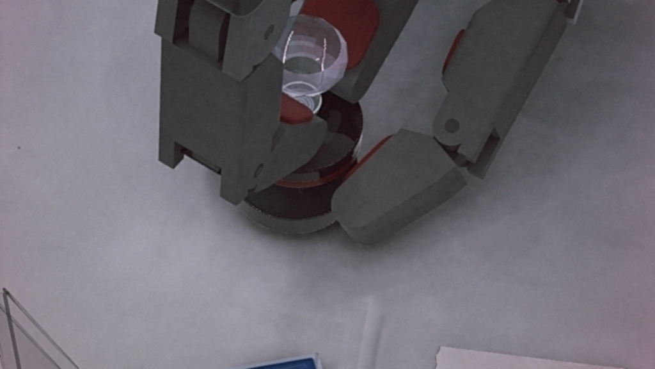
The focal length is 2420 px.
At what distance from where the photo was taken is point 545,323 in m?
0.98

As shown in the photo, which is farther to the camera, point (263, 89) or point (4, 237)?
point (4, 237)

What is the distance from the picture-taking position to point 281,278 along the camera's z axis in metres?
0.98

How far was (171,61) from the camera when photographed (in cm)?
85.8

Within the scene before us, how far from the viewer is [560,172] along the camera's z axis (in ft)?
3.37

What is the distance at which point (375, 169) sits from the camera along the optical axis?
959 millimetres

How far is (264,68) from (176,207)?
0.538 feet

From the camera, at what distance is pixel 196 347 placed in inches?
37.82

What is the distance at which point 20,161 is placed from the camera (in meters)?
1.01

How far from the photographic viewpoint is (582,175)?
1026 millimetres

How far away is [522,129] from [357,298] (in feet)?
0.38

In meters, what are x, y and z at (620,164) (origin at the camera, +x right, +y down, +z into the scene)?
(0.124, -0.008, 1.030)

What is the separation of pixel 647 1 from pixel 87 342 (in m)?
0.31

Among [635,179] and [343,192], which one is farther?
[635,179]

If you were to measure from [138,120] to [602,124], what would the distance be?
0.654ft

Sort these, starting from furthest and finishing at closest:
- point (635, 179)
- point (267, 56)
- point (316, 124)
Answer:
1. point (635, 179)
2. point (316, 124)
3. point (267, 56)

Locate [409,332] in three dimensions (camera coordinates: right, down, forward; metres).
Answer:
(0.033, 0.059, 0.971)

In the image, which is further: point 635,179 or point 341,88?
point 635,179

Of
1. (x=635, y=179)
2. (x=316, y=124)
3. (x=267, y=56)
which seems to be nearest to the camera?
(x=267, y=56)

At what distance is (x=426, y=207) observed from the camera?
97.9 cm

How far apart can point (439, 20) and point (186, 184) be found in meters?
0.14

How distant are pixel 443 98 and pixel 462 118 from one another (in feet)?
0.30

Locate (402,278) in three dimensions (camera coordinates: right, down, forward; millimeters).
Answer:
(30, 38, 987)
